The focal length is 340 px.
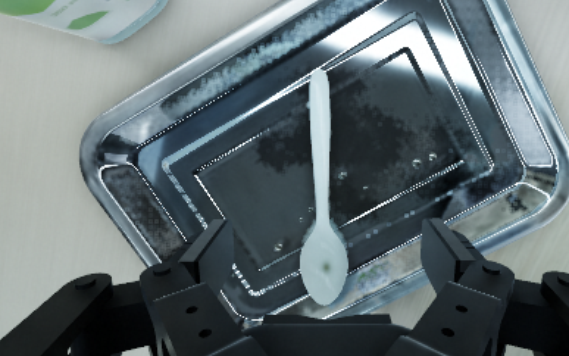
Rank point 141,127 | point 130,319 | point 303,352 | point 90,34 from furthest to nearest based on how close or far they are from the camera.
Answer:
point 141,127
point 90,34
point 130,319
point 303,352

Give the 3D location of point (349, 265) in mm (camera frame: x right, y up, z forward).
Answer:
(46, -58, 229)

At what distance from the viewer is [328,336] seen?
77 mm

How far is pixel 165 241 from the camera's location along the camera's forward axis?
23.2 centimetres

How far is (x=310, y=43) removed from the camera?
0.193 m

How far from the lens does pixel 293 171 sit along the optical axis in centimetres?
21.6

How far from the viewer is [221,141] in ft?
0.710

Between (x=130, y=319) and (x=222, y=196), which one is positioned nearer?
(x=130, y=319)

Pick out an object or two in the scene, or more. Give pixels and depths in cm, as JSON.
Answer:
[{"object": "white spoon", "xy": [333, 265], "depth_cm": 22.7}]

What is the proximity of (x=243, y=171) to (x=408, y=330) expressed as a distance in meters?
0.158

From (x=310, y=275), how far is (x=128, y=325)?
0.461 feet

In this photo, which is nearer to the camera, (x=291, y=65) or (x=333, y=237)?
(x=291, y=65)

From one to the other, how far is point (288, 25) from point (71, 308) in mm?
154

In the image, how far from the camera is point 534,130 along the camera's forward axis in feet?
0.581

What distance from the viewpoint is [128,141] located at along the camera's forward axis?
220 mm

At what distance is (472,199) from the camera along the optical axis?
205mm

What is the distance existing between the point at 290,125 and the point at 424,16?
10.2 cm

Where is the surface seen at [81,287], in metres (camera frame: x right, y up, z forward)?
(-0.053, -0.028, 0.101)
